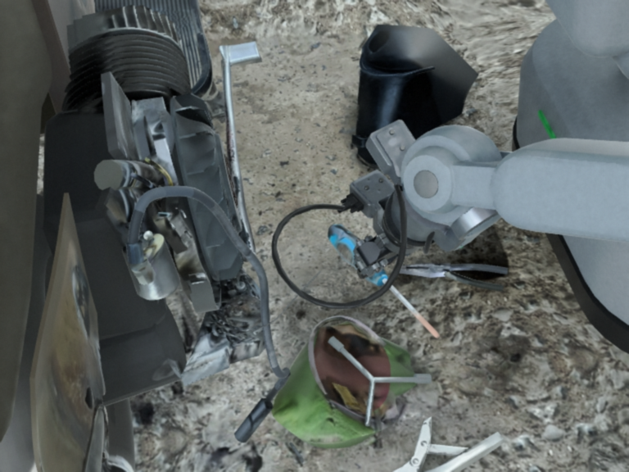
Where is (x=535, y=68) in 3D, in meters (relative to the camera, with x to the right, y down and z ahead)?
(0.314, -0.238, 1.430)

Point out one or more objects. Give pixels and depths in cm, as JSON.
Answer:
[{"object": "needle nose pliers", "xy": [425, 271], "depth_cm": 147.2}, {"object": "dark grey cable", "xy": [134, 246], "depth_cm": 88.9}]

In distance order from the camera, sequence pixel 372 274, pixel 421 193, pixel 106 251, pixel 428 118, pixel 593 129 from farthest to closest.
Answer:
pixel 428 118 → pixel 593 129 → pixel 372 274 → pixel 106 251 → pixel 421 193

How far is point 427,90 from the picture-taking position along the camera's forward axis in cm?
165.4

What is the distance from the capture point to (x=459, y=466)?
1239mm

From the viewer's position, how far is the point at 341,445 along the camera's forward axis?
4.210 feet

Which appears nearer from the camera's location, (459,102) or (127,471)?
(127,471)

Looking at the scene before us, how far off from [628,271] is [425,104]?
558 mm

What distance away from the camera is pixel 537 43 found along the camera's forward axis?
4.818 feet

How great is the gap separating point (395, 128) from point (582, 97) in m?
0.422

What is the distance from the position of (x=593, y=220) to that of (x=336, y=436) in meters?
0.544

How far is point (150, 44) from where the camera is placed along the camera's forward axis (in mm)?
1126

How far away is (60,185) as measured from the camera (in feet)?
3.294

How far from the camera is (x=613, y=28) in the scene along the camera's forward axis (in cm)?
109.8

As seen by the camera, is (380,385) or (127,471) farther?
(380,385)

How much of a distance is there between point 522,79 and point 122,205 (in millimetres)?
751

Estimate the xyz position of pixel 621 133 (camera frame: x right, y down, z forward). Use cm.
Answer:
(39.0, -13.0, 128.1)

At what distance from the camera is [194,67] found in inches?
54.53
